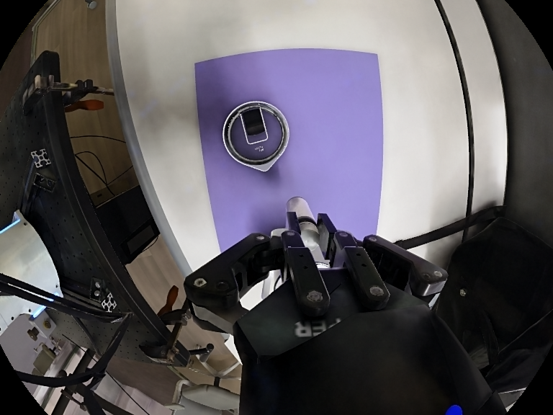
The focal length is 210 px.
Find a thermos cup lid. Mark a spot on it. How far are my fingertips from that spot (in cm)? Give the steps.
Where the fingertips would meet: pixel (305, 223), depth ≈ 17.3 cm
Thermos cup lid: pixel (256, 135), depth ≈ 26.7 cm
Forward = object depth - fingertip depth = 26.7 - 17.3 = 9.4 cm
Right of the fingertips ≈ -5.0 cm
Down from the fingertips ≈ -10.7 cm
Distance = √(forward² + right² + down²) = √(9.4² + (-5.0)² + (-10.7)²) = 15.1 cm
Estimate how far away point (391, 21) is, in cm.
20.5
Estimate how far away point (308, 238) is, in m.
0.161
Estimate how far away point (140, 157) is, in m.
0.281
